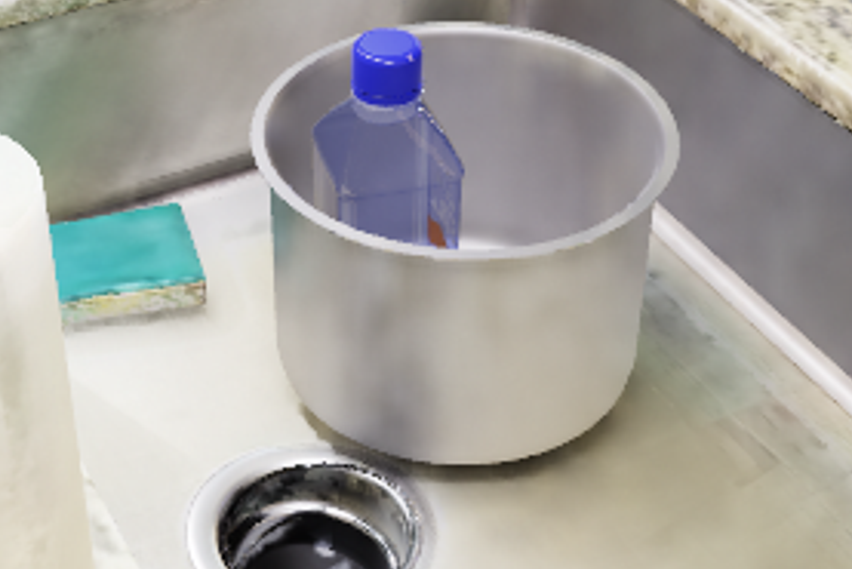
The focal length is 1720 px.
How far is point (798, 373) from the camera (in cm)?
85.8
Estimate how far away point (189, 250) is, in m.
0.91
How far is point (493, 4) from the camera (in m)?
1.02
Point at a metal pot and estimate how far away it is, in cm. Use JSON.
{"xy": [549, 262], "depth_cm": 72.9}
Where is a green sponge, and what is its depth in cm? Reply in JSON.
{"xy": [136, 266], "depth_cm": 89.9}
